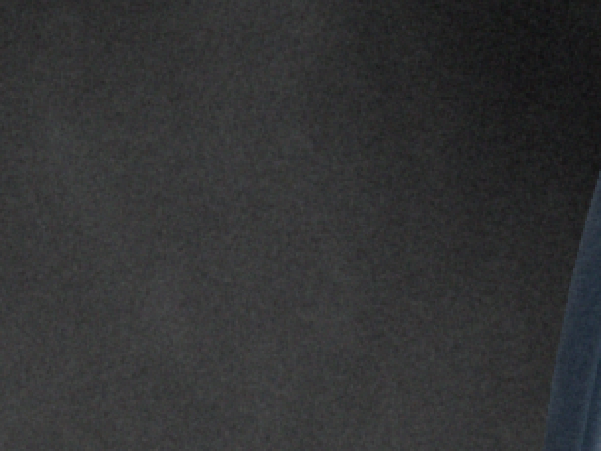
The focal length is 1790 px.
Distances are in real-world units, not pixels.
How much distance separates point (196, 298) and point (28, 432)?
23 millimetres

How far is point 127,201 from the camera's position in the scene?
19.3 centimetres

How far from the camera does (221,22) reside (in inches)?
7.53

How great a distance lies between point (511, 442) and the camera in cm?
22.8

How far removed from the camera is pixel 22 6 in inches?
7.14

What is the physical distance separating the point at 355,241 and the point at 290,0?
3.0 centimetres

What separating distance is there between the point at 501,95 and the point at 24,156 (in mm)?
57

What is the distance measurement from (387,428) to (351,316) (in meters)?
0.02

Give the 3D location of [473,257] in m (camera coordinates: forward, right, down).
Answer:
(0.216, 0.021, 0.004)

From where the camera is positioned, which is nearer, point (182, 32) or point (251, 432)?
point (182, 32)

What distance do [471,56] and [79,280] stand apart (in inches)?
2.03

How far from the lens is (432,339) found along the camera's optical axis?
0.22m

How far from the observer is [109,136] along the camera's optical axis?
0.623 ft

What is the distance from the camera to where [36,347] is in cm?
19.4

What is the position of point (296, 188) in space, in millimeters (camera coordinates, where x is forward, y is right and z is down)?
(202, 0, -4)

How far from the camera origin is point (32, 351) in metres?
0.19

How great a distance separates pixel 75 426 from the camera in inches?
7.85

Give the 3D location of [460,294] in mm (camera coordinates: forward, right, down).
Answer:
(217, 19, 8)

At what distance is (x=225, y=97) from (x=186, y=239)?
1.6 centimetres
